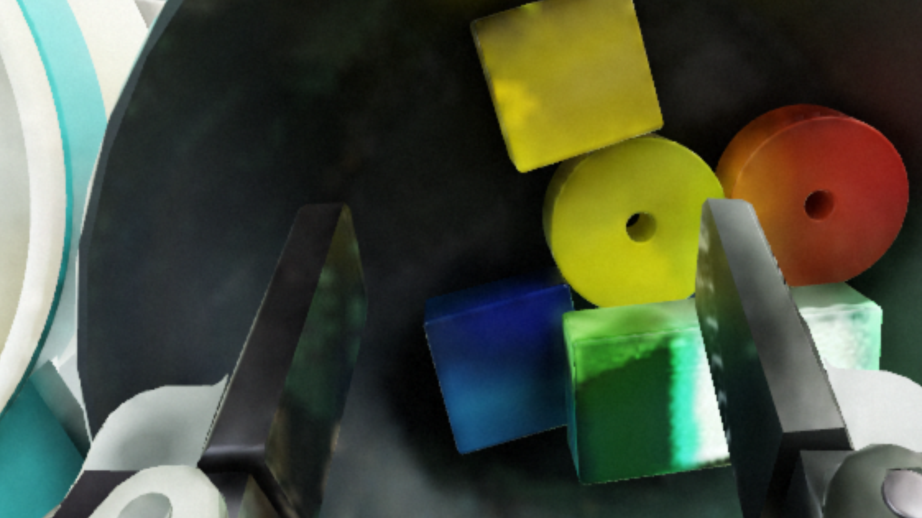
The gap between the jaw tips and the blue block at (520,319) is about 4cm.
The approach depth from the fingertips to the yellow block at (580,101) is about 4cm.
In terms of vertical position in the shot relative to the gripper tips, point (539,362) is further down.
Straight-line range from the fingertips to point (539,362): 5cm.
